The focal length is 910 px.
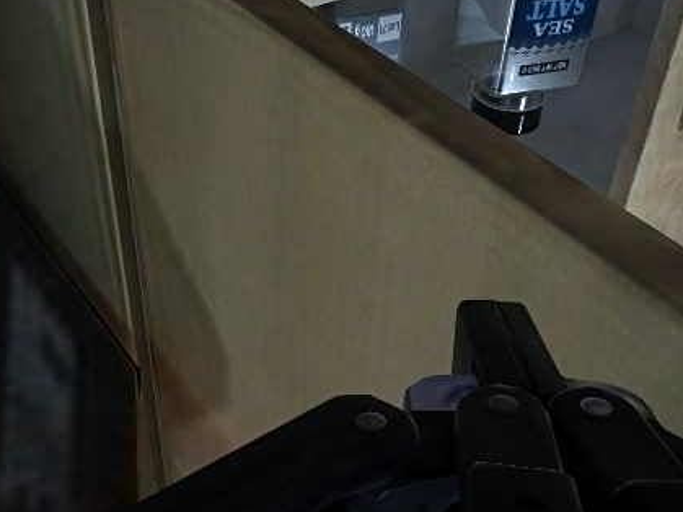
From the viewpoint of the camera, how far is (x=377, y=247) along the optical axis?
27.0 cm

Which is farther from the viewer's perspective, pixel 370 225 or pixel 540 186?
pixel 370 225

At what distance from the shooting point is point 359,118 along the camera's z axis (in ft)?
0.831

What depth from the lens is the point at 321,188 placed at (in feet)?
0.932

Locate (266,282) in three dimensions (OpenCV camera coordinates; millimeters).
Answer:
(-28, 10, 343)

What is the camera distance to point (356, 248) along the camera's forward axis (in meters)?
0.280

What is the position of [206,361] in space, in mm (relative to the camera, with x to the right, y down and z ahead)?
(-64, 50, 431)

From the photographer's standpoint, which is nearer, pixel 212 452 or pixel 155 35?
pixel 155 35

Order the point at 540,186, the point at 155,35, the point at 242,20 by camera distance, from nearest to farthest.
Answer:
the point at 540,186, the point at 242,20, the point at 155,35

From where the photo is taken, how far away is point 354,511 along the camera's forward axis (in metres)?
0.114

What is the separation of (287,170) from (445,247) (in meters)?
0.076

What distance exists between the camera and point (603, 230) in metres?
0.205

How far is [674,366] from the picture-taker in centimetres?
19.2

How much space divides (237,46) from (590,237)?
143mm

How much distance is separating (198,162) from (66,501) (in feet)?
0.634

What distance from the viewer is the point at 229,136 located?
324 mm

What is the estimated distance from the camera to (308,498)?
0.103 meters

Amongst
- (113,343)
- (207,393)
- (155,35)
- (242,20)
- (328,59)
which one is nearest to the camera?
(328,59)

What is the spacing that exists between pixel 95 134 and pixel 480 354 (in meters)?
0.319

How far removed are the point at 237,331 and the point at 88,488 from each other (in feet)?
0.424

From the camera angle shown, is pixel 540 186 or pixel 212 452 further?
pixel 212 452

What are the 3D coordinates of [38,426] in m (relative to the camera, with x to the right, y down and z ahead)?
(-0.159, 0.089, 0.472)

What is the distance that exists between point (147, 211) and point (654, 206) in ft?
1.564
